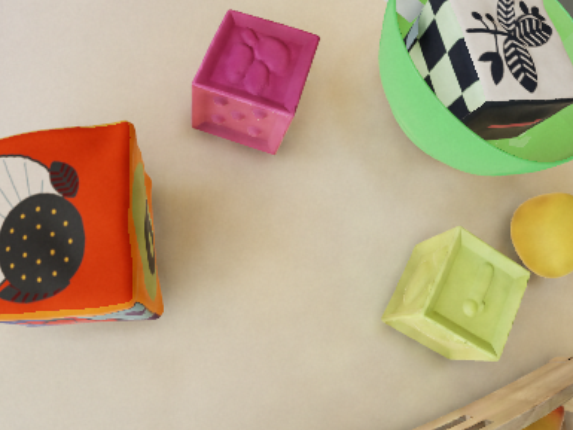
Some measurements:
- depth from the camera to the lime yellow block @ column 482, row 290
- about 21.7 centimeters
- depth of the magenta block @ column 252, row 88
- about 22.2 centimeters
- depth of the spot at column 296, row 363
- about 24.4 centimeters
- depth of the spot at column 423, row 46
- about 25.0 centimeters
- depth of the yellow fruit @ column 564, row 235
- about 24.1 centimeters
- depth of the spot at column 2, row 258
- about 15.1 centimeters
